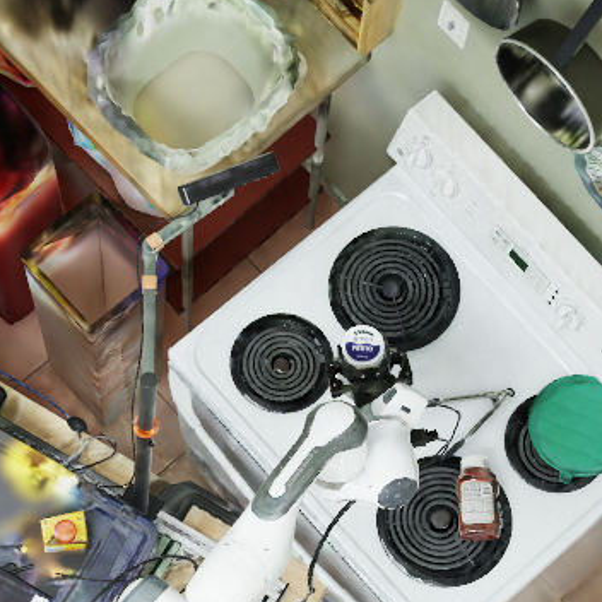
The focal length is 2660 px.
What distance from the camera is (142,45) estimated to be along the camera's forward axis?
194.22 inches

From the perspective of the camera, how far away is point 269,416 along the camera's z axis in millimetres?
4858

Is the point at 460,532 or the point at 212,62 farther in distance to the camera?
the point at 212,62

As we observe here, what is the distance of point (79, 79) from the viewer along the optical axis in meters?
5.052

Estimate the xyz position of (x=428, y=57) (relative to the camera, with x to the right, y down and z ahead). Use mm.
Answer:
(234, -447, 4877)

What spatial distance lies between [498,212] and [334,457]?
0.728 metres

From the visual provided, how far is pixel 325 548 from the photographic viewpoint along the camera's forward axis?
16.139 feet

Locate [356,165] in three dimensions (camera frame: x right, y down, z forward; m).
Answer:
(0.118, -0.289, 5.650)

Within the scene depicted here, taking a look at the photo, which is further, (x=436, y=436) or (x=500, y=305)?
(x=500, y=305)

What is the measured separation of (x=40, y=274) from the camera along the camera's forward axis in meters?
5.052

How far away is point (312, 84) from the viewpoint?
5.067 meters

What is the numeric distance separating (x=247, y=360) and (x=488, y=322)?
453mm

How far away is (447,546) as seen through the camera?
188.12 inches

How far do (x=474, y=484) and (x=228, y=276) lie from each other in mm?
1250

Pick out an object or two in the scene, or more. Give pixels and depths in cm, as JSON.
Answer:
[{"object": "green pot holder", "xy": [561, 431], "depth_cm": 485.2}, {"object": "large container", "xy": [194, 110], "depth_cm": 503.5}]

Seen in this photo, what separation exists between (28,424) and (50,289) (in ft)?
0.853

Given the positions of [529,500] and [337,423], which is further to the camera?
[529,500]

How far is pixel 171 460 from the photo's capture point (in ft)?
18.761
